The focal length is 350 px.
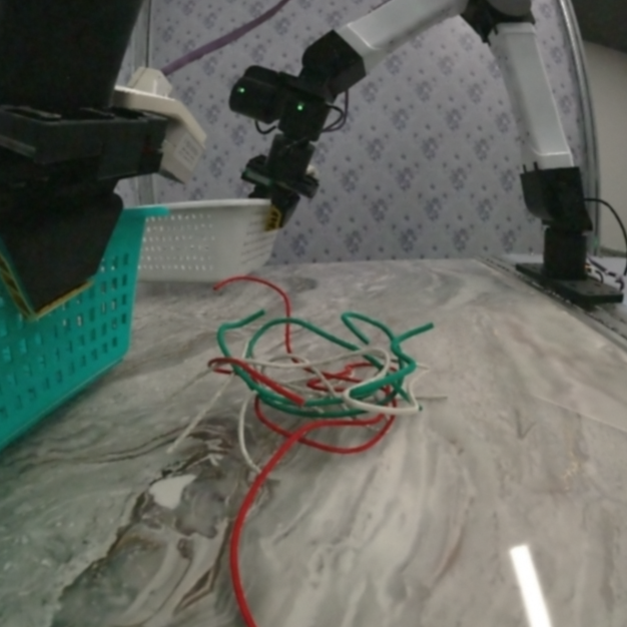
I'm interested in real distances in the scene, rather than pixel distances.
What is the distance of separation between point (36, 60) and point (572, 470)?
0.241m

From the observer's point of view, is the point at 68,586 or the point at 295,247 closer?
the point at 68,586

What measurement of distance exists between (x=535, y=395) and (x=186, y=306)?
390 mm

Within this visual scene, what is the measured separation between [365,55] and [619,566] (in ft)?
1.560

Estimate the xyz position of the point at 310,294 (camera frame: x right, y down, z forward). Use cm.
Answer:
(-0.3, -2.3, 43.5)

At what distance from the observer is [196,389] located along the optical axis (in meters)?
0.216

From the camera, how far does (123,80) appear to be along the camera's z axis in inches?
24.04

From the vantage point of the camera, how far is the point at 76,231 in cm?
10.6

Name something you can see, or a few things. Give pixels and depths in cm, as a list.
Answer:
- red cable (263,473): 11.3 cm
- white cable (379,409): 10.9 cm
- green cable (358,393): 11.3 cm

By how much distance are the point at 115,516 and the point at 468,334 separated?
10.66 inches

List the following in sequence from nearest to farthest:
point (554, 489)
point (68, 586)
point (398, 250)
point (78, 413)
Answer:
1. point (68, 586)
2. point (554, 489)
3. point (78, 413)
4. point (398, 250)

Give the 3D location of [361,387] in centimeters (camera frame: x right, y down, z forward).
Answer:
(1.6, 2.4, 11.4)

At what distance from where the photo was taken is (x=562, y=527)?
86mm

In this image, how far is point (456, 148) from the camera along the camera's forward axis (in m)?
0.635

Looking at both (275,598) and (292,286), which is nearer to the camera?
(275,598)

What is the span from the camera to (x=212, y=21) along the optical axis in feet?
1.984

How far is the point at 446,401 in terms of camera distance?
180 millimetres

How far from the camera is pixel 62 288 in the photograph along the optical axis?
0.370ft
